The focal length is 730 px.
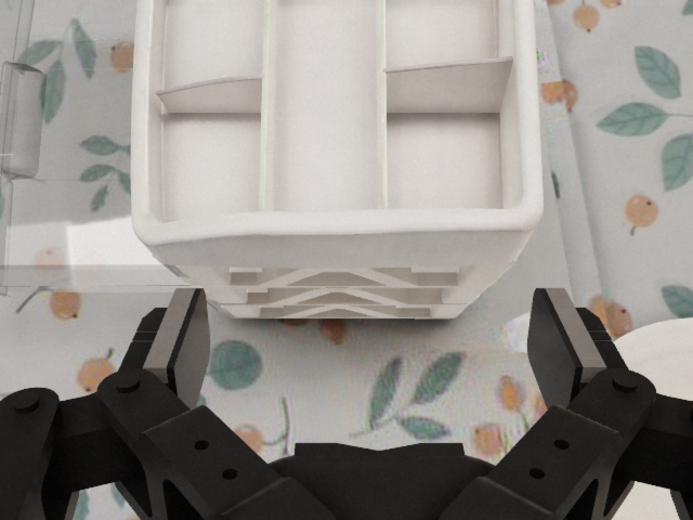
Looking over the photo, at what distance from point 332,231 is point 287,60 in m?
0.100

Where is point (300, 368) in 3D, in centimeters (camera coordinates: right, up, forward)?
(-3.0, -7.2, 48.5)

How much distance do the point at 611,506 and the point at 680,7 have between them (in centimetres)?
49.4

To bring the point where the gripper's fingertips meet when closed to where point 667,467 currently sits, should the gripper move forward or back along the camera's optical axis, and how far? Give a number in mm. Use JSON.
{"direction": "back", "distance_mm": 52}

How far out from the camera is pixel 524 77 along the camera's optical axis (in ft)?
0.856

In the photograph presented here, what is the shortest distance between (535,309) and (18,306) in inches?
15.99

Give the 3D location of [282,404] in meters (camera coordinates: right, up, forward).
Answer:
(-0.042, -0.095, 0.480)

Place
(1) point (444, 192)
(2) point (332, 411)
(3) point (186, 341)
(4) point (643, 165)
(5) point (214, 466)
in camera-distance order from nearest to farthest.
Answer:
(5) point (214, 466), (3) point (186, 341), (1) point (444, 192), (2) point (332, 411), (4) point (643, 165)

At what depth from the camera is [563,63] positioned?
0.529 meters

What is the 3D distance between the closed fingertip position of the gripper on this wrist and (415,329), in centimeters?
29.7

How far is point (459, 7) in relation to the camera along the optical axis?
32.7 centimetres

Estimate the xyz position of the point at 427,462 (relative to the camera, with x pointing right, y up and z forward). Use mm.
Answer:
(14, -36, 130)

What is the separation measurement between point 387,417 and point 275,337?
90 mm

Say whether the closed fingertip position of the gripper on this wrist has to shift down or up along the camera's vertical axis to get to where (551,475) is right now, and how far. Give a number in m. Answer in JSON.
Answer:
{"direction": "down", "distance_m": 0.022}

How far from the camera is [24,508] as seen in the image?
0.120 metres

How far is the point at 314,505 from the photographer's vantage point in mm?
110

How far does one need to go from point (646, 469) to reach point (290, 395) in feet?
1.149

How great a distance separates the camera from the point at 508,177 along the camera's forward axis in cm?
28.9

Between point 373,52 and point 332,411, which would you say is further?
point 332,411

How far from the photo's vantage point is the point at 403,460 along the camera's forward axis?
0.130 m

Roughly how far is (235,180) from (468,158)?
0.326 ft

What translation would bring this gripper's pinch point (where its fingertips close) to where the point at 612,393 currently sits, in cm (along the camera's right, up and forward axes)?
(4.7, -1.4, -5.3)

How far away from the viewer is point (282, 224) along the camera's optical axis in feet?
0.867

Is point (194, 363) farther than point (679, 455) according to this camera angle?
Yes

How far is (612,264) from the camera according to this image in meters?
0.498

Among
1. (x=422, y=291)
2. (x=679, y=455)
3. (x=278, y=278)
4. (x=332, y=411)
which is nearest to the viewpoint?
(x=679, y=455)

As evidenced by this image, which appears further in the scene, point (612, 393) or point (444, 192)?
point (444, 192)
